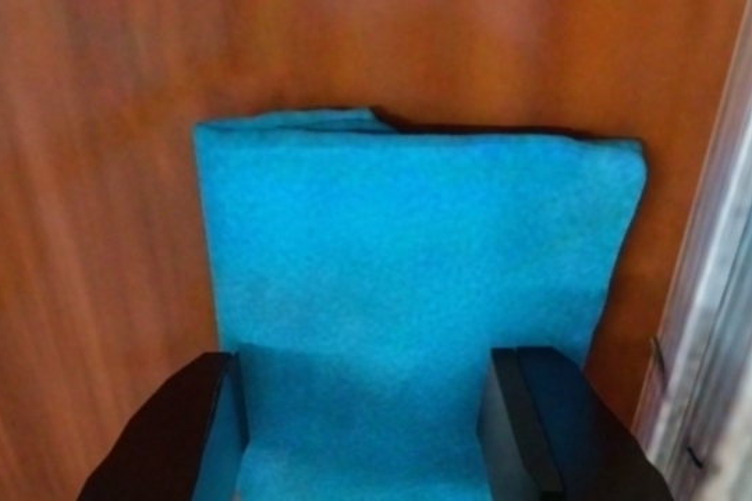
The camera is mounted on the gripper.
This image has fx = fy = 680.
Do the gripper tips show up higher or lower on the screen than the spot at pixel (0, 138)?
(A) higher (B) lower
(B) lower
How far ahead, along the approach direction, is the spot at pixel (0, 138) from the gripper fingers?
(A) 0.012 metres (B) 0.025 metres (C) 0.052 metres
(B) 0.025 metres
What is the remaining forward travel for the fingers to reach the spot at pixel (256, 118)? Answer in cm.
0.6 centimetres
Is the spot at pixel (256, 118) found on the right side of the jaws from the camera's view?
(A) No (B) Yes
(A) No
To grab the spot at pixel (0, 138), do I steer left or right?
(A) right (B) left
(B) left
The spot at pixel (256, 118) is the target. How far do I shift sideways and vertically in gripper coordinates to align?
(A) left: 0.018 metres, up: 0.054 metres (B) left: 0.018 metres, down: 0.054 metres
(A) left: 0.018 metres, up: 0.054 metres
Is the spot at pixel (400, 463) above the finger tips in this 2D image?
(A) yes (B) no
(B) no
